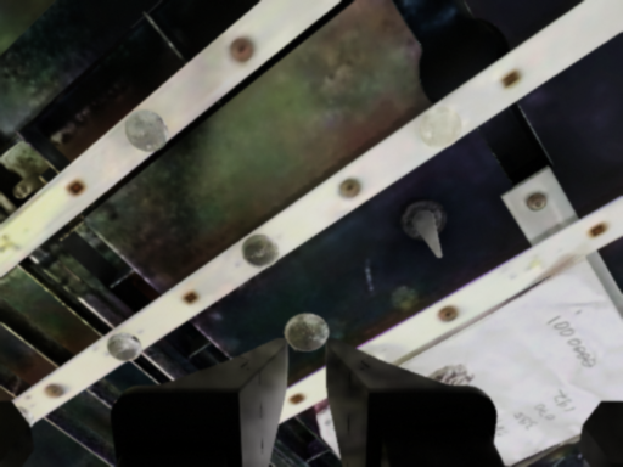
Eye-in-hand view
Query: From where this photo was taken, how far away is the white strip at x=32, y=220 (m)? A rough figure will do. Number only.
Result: 0.21
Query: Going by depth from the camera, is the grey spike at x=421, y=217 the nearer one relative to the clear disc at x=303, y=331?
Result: no
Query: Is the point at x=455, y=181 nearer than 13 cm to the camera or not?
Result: no
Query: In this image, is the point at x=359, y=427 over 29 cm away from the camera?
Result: no
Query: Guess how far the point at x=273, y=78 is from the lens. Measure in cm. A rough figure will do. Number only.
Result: 19
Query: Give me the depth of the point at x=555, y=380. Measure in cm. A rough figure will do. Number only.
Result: 25
